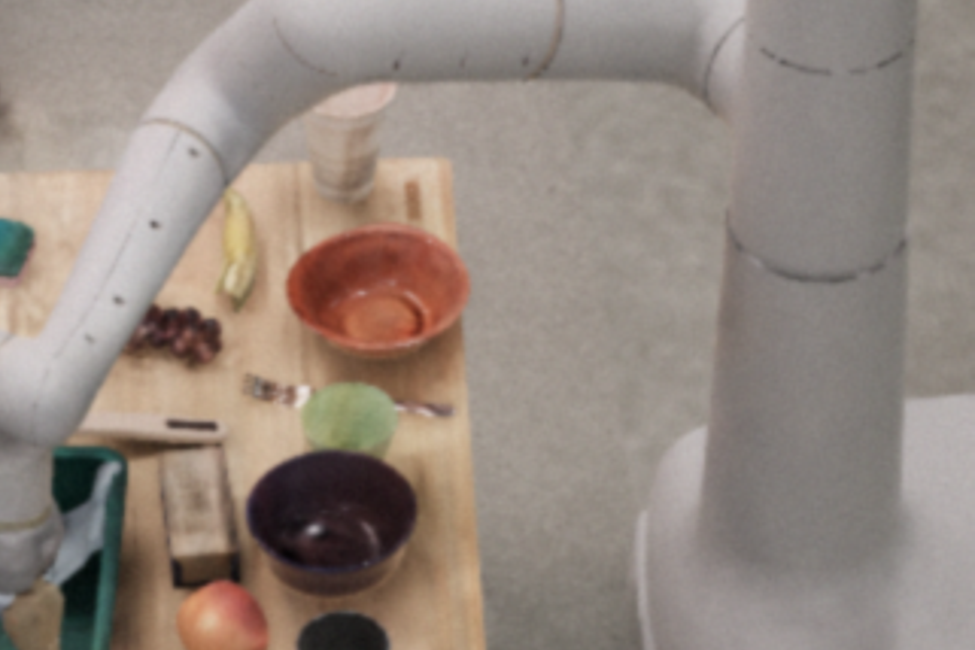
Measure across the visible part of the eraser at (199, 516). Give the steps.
Actual span ~ 6.0 cm
Edge pixels: (164, 521), (233, 512)
Apparent span = sqrt((233 - 164)**2 + (521 - 512)**2) = 70 px
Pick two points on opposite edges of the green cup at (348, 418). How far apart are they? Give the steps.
Actual span ~ 8.4 cm
Edge pixels: (300, 413), (397, 425)
Apparent span = sqrt((397 - 300)**2 + (425 - 413)**2) = 98 px
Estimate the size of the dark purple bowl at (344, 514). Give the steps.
Actual span ~ 14.3 cm
Edge pixels: (246, 523), (415, 523)
Apparent span = 415 - 246 = 169 px
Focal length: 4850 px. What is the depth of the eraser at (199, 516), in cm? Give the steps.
Depth = focal length * actual span / apparent span = 4850 * 6.0 / 70 = 415.7 cm
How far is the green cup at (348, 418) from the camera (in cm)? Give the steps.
Depth = focal length * actual span / apparent span = 4850 * 8.4 / 98 = 415.7 cm
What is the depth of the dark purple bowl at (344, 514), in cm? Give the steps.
Depth = focal length * actual span / apparent span = 4850 * 14.3 / 169 = 410.4 cm
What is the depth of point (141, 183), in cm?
392.3
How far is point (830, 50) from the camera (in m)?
3.89
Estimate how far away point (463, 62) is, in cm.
395.1
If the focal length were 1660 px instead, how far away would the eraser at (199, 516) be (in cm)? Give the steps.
Depth = focal length * actual span / apparent span = 1660 * 6.0 / 70 = 142.3 cm
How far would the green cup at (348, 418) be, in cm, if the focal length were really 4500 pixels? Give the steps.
Depth = focal length * actual span / apparent span = 4500 * 8.4 / 98 = 385.7 cm
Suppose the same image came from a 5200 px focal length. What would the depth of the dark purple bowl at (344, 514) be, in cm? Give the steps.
Depth = focal length * actual span / apparent span = 5200 * 14.3 / 169 = 440.0 cm
